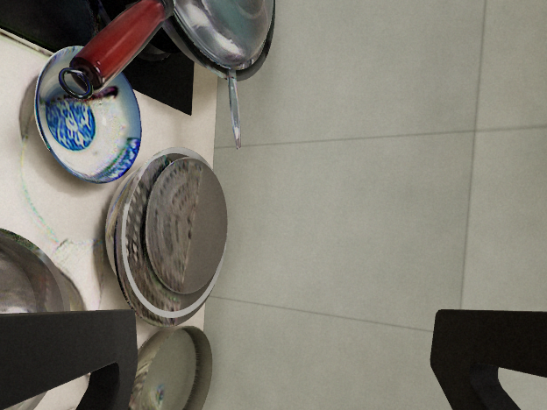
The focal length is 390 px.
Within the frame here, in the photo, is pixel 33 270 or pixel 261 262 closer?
pixel 33 270

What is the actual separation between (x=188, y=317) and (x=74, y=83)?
376 mm

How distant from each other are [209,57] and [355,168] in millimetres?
300

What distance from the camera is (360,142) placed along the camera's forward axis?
2.251 ft

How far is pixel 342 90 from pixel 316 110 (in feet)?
0.169

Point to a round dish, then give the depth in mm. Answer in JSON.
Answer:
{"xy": [169, 358], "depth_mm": 672}

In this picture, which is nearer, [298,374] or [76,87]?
[76,87]

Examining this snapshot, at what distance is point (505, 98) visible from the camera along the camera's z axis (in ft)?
2.004

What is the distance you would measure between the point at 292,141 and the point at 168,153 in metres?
0.249

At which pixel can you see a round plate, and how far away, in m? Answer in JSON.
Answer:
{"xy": [136, 265], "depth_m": 0.511}

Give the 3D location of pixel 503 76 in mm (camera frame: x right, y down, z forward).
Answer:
(318, -175, 615)

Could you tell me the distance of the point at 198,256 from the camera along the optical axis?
0.628 meters

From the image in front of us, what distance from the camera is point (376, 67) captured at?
68.9 centimetres

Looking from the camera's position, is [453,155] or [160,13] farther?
[453,155]

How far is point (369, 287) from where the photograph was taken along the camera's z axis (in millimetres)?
655

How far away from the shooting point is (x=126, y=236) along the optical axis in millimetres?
496

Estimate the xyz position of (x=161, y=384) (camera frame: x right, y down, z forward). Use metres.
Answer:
(-0.198, 0.318, 0.652)

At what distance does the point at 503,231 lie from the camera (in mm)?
592

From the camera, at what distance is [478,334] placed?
77 millimetres
